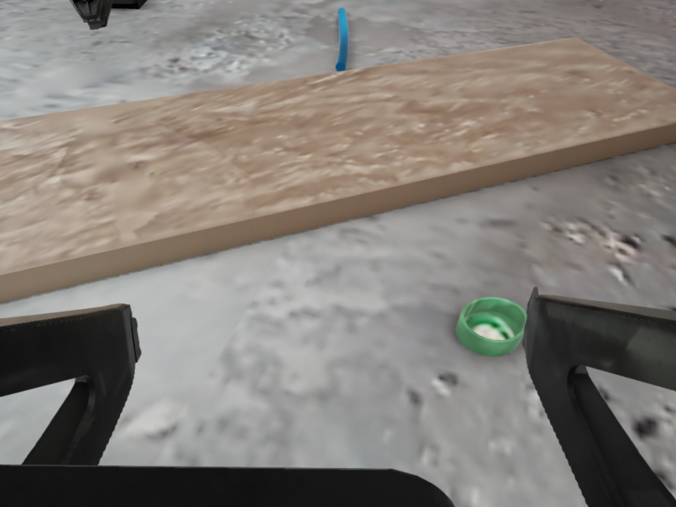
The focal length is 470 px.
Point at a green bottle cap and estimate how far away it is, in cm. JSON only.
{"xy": [484, 323], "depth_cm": 24.2}
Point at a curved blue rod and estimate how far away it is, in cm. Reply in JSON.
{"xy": [343, 49], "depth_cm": 46.7}
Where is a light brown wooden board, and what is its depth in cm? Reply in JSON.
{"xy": [516, 101], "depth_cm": 37.6}
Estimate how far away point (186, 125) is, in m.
0.338
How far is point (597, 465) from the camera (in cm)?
7.5
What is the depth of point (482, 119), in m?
0.355
